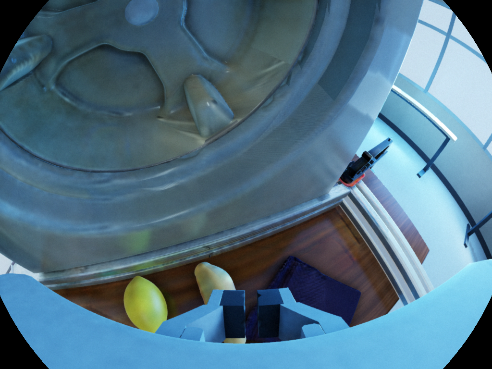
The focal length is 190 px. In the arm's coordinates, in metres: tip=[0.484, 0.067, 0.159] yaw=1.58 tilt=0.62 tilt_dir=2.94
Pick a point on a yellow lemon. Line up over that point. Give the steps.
Yellow lemon: pixel (150, 313)
Spot straight below the gripper: (237, 307)
Offset right in the picture ≈ -0.074 m
Offset up in the picture ≈ -0.013 m
Picture right, in the arm's axes = (cos(yaw), sin(yaw)) = (cos(1.58), sin(1.58)) = (-0.009, 1.000)
Picture up, in the arm's axes = (-sin(yaw), cos(yaw)) = (-1.000, -0.009)
Move = offset right * picture right + offset up * picture up = -0.074 * (-0.009, 1.000) + (-0.013) * (-1.000, -0.009) = (0.014, -0.074) m
New position = tip + move = (0.484, 0.067) + (0.014, -0.074) = (0.498, -0.007) m
Length of the move = sqrt(0.014^2 + (-0.074)^2) = 0.075 m
Lined up before moving (within 0.02 m)? 0.075 >= 0.02, so no
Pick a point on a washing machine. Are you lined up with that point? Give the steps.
Washing machine: pixel (275, 139)
Spot straight below the gripper: (237, 307)
Offset right in the picture ≈ 0.018 m
Offset up in the picture ≈ 0.104 m
Picture right, in the arm's axes = (cos(yaw), sin(yaw)) = (cos(1.58), sin(1.58)) = (-0.009, 1.000)
Picture up, in the arm's axes = (-sin(yaw), cos(yaw)) = (-1.000, -0.009)
Move = offset right * picture right + offset up * picture up = 0.018 * (-0.009, 1.000) + 0.104 * (-1.000, -0.009) = (-0.104, 0.017) m
New position = tip + move = (0.484, 0.067) + (-0.104, 0.017) = (0.380, 0.084) m
Length of the move = sqrt((-0.104)^2 + 0.017^2) = 0.105 m
Lined up (within 0.02 m)? 0.105 >= 0.02, so no
